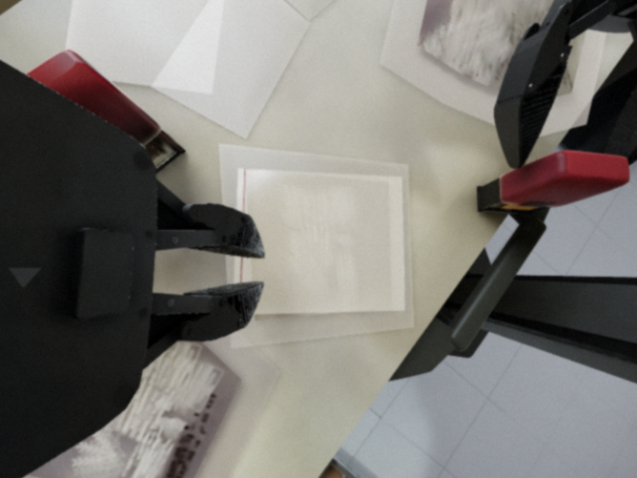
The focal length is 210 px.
Figure out whether the flat translucent sheet at (242, 93) lies left or right of the hand. For alignment with the flat translucent sheet at (242, 93), the direction of travel is left.
To point the jaws dead-on at the point at (364, 15), how much should they move horizontally and vertically in the end effector's frame? For the TCP to aim directly at the point at (364, 15), the required in-plane correction is 9.9 cm to the right and 30.6 cm up.
how far sideways is the point at (440, 256) from the tool tip The lateral move that lines the hand up with the point at (440, 256) is 18.2 cm to the right.
